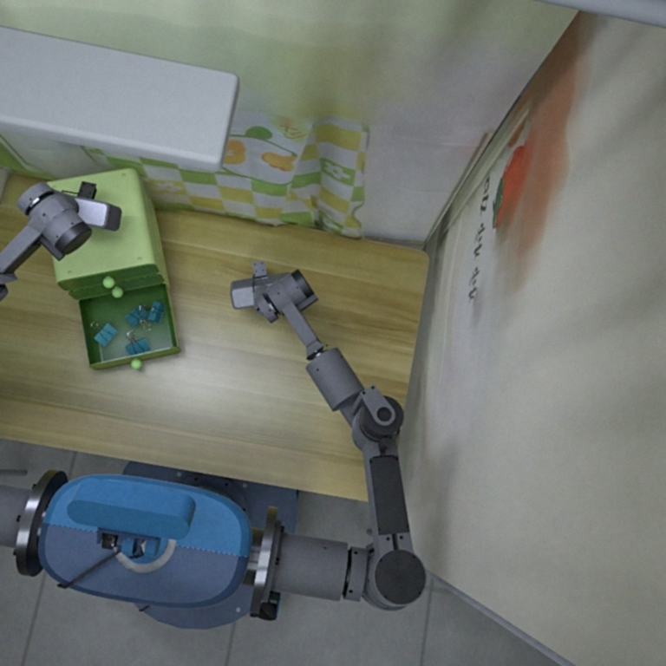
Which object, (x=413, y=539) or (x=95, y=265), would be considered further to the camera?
(x=413, y=539)

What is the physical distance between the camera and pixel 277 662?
6.902ft

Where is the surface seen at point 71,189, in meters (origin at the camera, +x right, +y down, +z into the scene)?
(-0.521, -0.286, 1.356)

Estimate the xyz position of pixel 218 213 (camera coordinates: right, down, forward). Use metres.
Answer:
(-0.266, -0.278, 1.585)

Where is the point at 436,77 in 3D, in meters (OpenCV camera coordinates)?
(0.149, -0.367, 0.978)

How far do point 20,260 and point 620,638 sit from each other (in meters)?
0.945

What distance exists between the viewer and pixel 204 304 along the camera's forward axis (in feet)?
5.108

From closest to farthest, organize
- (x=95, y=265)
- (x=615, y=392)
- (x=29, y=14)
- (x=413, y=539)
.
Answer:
(x=615, y=392), (x=29, y=14), (x=95, y=265), (x=413, y=539)

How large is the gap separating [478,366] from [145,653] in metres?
1.534

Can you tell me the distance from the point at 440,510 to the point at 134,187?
866mm

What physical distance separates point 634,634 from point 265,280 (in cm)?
102.3

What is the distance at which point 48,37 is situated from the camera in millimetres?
599

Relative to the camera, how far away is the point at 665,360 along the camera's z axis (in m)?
0.592

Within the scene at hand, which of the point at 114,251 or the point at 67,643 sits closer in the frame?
the point at 114,251

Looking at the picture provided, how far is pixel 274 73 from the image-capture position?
99.7 centimetres

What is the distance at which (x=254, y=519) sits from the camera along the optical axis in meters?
1.916

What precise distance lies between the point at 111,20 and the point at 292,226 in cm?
74.1

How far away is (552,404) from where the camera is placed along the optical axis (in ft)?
2.708

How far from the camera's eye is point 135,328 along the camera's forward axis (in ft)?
5.000

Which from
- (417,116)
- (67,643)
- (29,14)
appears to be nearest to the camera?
(29,14)

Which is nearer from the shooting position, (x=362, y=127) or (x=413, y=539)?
(x=362, y=127)

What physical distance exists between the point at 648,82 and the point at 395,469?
65.8 centimetres

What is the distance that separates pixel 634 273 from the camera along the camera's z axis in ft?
2.236
